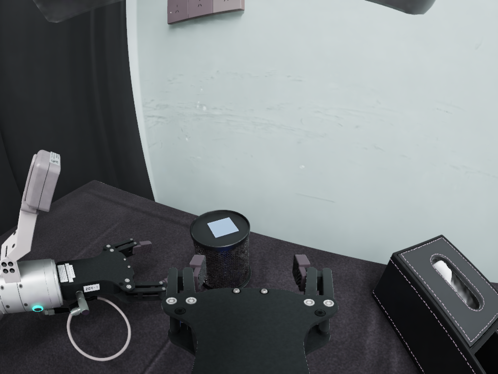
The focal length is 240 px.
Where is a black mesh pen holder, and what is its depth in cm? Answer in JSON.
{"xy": [222, 223], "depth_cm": 33.4}
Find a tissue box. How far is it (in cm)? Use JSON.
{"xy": [417, 258], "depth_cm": 25.3}
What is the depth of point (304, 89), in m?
0.55
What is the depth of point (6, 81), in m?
0.36
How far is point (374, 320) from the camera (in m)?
0.27
